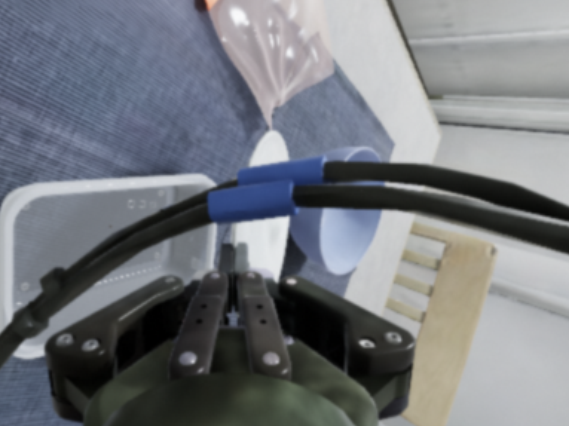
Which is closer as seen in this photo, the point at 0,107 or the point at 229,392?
the point at 229,392

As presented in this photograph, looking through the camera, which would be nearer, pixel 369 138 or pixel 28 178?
pixel 28 178

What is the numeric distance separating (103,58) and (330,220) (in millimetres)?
355

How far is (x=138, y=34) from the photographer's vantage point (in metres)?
0.252

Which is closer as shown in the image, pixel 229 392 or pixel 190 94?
pixel 229 392

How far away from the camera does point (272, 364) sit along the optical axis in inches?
4.57

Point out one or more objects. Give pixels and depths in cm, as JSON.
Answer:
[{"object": "chair", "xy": [443, 342], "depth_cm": 90.7}]

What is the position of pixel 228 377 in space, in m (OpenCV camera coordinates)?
(-0.013, 0.034, 0.083)

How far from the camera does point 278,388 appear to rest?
8.3 centimetres

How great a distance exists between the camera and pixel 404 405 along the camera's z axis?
143 millimetres

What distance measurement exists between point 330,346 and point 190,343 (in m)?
0.061

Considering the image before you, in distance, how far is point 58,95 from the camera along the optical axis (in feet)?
0.724

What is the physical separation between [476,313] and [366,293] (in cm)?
31.7

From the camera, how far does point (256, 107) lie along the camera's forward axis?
373 millimetres

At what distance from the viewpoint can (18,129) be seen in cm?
20.8

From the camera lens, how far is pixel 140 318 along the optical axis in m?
0.145

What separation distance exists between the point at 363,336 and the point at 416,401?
0.861 m

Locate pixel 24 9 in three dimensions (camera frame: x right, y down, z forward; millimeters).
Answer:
(-156, -122, 192)
